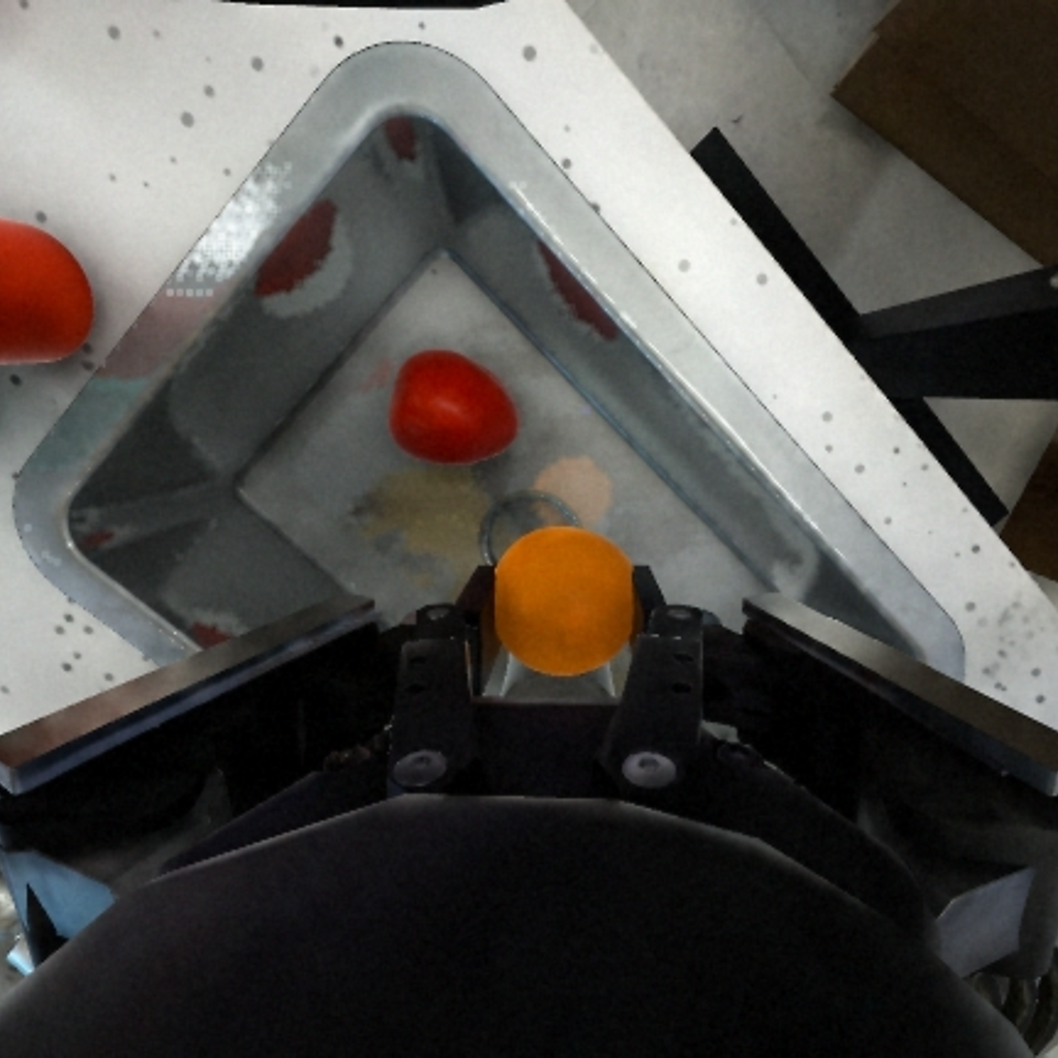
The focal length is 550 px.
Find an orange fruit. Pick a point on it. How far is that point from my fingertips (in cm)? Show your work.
Where the fingertips would meet: pixel (564, 591), depth ≈ 16.4 cm
Orange fruit: pixel (581, 574), depth ≈ 13.7 cm
Ahead = object depth - fingertip depth = 13.7 - 16.4 = -2.7 cm
Right of the fingertips ≈ 0.5 cm
Down from the fingertips ≈ -0.7 cm
Distance = sqrt(ahead^2 + right^2 + down^2) = sqrt((-2.7)^2 + 0.5^2 + (-0.7)^2) = 2.8 cm
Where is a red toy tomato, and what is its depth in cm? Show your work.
Pixel: (434, 400)
Edge pixels: (390, 406), (516, 406)
Size in pixels = 516 - 390 = 126 px
Physical size ≈ 4.4 cm
Distance from the camera = focal length * physical size / size in pixels = 550 * 4.4 / 126 = 19.2 cm
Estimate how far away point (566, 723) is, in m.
0.08
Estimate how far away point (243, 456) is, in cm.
21.4
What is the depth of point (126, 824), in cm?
6.4
